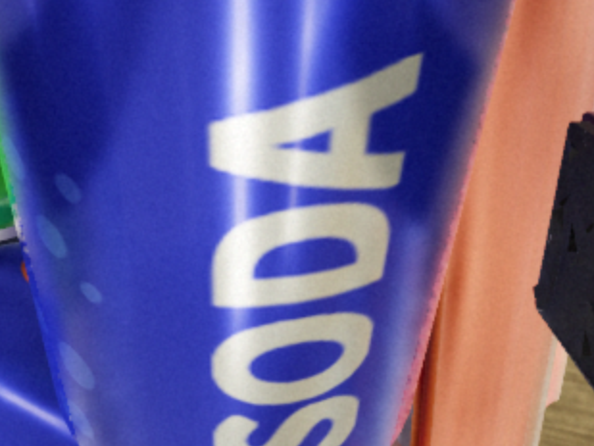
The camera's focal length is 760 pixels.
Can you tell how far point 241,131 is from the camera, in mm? 70 millimetres
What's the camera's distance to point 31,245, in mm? 94 millimetres
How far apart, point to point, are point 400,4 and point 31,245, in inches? 2.2 inches
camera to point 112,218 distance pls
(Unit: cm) 7.9 centimetres
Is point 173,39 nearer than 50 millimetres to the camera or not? no
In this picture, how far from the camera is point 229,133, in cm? 7.0 centimetres
